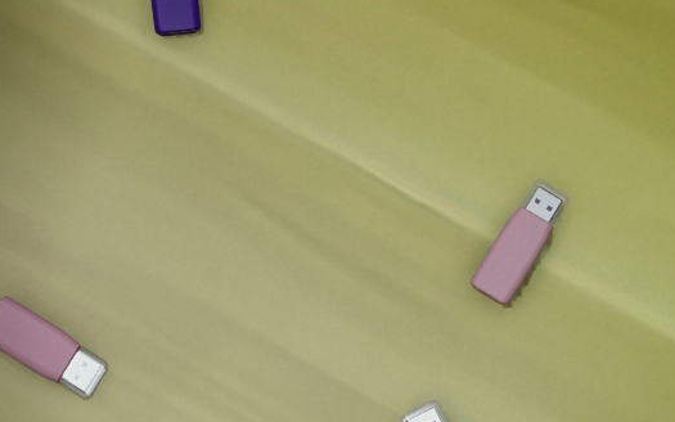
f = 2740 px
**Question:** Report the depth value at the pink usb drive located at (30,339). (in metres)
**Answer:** 1.136

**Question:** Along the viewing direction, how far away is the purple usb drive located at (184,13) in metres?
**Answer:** 1.158

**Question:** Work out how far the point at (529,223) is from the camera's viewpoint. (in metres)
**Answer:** 1.137

